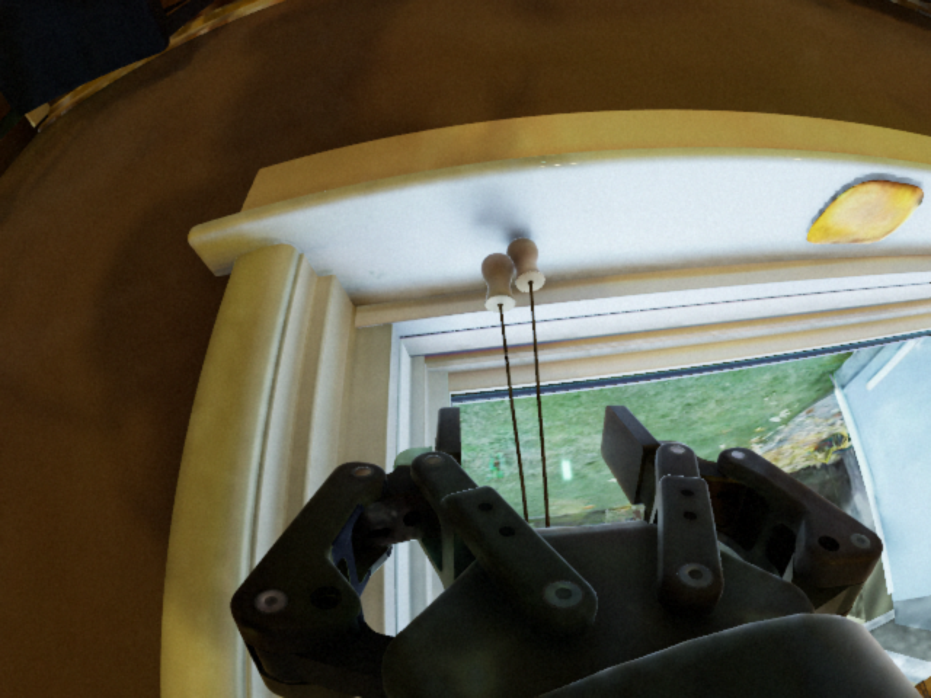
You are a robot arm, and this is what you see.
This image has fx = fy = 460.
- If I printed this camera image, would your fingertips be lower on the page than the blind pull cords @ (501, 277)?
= Yep.
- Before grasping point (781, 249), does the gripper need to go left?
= Nope.
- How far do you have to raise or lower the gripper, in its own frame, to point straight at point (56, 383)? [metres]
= down 0.019
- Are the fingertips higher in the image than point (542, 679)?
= Yep.
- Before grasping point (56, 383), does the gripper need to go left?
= Yep.
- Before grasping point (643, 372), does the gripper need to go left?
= Nope.
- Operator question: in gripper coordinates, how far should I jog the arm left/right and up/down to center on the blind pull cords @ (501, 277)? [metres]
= left 0.003 / up 0.046
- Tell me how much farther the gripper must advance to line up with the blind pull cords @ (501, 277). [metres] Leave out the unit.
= 0.086
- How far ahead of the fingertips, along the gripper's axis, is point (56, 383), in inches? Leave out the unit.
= 3.5
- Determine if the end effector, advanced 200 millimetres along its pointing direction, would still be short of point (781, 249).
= Nope.
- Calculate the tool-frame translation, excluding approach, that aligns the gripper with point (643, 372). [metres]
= right 0.109 / down 0.027
